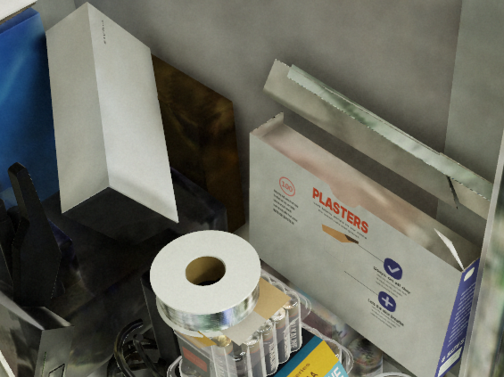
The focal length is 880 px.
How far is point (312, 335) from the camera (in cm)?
51.8
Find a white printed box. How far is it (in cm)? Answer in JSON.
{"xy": [408, 257], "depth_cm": 45.6}
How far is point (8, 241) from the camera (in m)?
0.503
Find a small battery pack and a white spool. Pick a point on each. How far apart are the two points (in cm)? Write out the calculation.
Small battery pack: pixel (264, 343), depth ≈ 46.9 cm
White spool: pixel (236, 271), depth ≈ 47.1 cm
Gap in the image plane ≈ 4.1 cm
Depth gap = 47.1 − 46.9 = 0.2 cm
Straight-line distance = √(gap in the image plane² + depth gap²) = √(4.1² + 0.2²) = 4.1 cm
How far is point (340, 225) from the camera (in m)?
0.486
